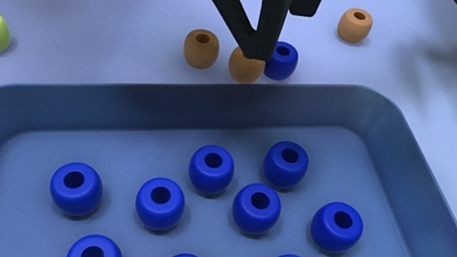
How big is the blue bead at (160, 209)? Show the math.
Actual size ≈ 2.9 cm
Edges: (160, 177), (160, 229)
Apparent size = 229 − 177 = 52 px
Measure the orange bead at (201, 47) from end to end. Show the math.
Actual size ≈ 3.0 cm
Edges: (201, 29), (201, 69)
Apparent size = 69 − 29 = 40 px
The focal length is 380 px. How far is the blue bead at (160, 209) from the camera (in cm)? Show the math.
Distance = focal length × actual size ÷ apparent size = 380 × 2.9 ÷ 52 = 21.2 cm
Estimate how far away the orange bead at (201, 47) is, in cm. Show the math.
Distance = focal length × actual size ÷ apparent size = 380 × 3.0 ÷ 40 = 28.5 cm
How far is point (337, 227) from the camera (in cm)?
21.4
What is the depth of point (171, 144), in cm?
25.6
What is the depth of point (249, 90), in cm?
24.7
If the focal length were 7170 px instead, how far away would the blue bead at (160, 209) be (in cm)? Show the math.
Distance = focal length × actual size ÷ apparent size = 7170 × 2.9 ÷ 52 = 399.9 cm
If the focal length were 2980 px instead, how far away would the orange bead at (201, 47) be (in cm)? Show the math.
Distance = focal length × actual size ÷ apparent size = 2980 × 3.0 ÷ 40 = 223.5 cm
